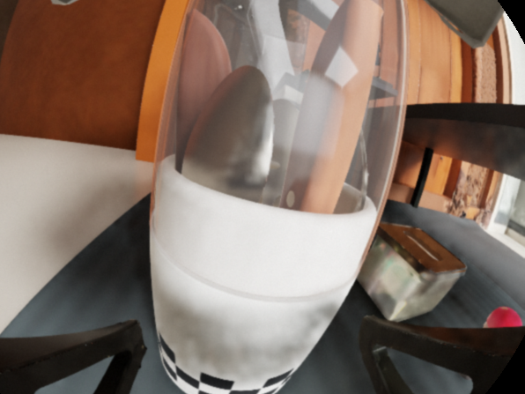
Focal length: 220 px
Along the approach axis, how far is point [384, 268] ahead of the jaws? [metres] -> Roughly 0.147 m.
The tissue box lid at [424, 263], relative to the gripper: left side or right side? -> I'm going with right.
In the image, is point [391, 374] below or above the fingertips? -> In the image, point [391, 374] is below the fingertips.
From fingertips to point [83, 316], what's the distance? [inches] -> It's 6.9 in.
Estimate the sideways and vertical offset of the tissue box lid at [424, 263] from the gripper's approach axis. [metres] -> It's 0.187 m to the right and 0.021 m down.
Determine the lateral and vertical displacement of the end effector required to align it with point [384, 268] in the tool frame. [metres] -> To line the gripper up with point [384, 268] in its own frame, it should move 0.171 m to the right and 0.043 m down.
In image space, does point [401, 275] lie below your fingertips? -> No.
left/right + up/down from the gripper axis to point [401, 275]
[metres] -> The alignment correction needed for point [401, 275] in the gripper frame is 0.175 m to the right and 0.042 m down.
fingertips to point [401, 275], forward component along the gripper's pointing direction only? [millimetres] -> Looks like 117 mm.
